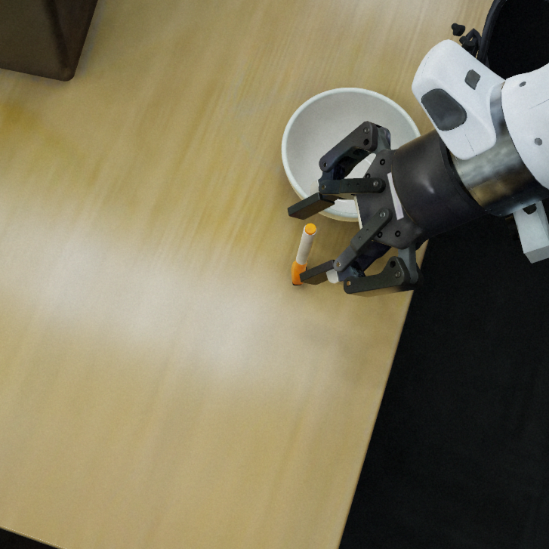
What's the range from the camera to the pen at (310,227) in millimeters?
Answer: 775
How far is the spot at pixel (52,137) from where the picture was taken in millimeters?
Answer: 917
Distance of the spot at pixel (265,318) from camera < 1300 mm?
Answer: Yes
Camera-to-spot at pixel (214,170) range in millimeters?
Answer: 919
is the spot at pixel (542,124) nearer to camera compared to the spot at pixel (259,279)
Answer: Yes
